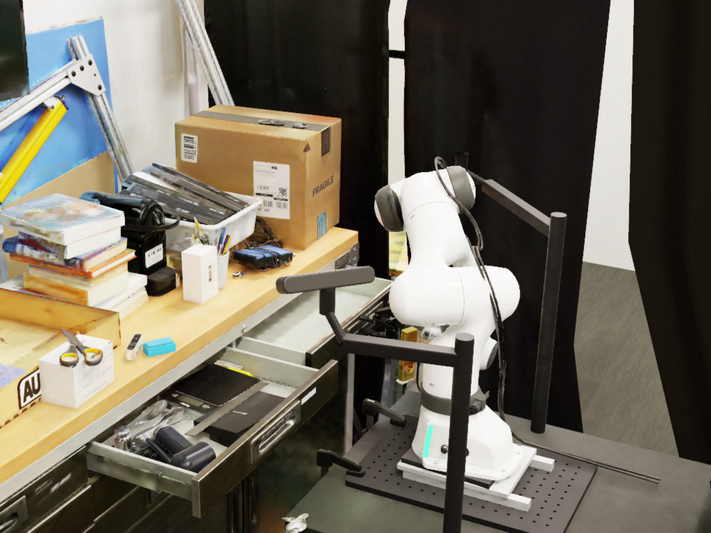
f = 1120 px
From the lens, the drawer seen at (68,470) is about 7.1 ft away.
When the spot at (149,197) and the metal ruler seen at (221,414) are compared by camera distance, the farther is the spot at (149,197).
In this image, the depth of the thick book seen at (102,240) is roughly 8.3 ft.
